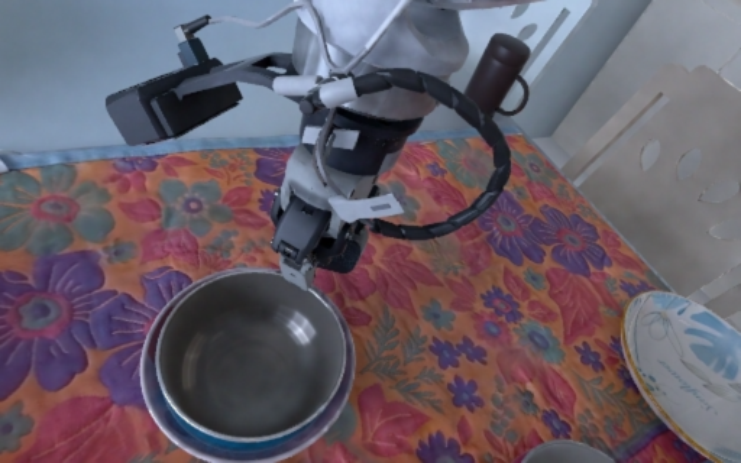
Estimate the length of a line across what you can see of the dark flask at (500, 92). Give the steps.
Actual size ≈ 9.9 cm
Edges: (470, 77), (525, 105)
Size in the image = √((525 − 470)² + (105 − 77)²) = 62 px
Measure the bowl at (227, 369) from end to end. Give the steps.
Actual size ≈ 12.0 cm
Edges: (156, 361), (345, 361)
Size in the image = 345 − 156 = 189 px
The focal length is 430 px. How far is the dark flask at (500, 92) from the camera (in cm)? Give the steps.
Distance from the camera = focal length × actual size / size in the image = 430 × 9.9 / 62 = 68.7 cm
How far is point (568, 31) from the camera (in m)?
0.938
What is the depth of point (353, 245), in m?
0.306
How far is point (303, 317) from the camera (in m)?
0.348
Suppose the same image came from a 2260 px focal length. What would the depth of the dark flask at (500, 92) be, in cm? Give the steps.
Distance from the camera = focal length × actual size / size in the image = 2260 × 9.9 / 62 = 360.9 cm
